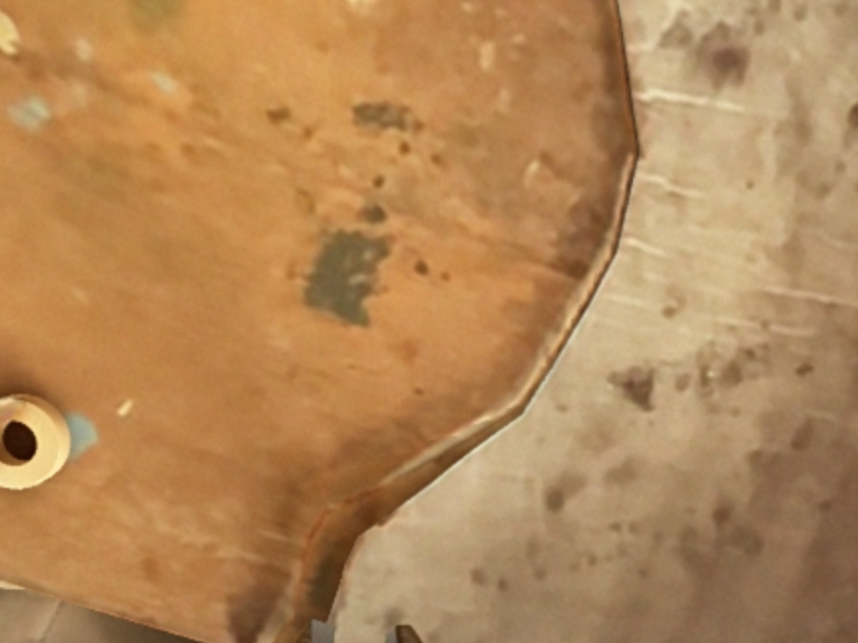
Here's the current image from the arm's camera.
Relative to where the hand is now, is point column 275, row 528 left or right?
Left.
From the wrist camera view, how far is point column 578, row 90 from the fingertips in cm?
17.8 cm.
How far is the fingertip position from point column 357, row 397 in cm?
11.7 cm.
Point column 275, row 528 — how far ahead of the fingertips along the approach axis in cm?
8.4 cm.
